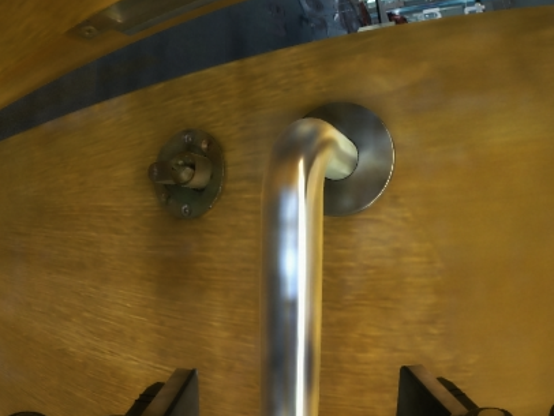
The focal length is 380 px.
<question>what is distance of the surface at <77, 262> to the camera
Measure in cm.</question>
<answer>23.6 cm.</answer>
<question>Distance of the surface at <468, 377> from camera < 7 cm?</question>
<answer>Nope.</answer>
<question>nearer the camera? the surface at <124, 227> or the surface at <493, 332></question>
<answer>The surface at <493, 332>.</answer>
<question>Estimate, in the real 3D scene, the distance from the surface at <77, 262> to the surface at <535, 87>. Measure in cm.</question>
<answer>28.2 cm.</answer>
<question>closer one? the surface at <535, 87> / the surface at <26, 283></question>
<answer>The surface at <535, 87>.</answer>
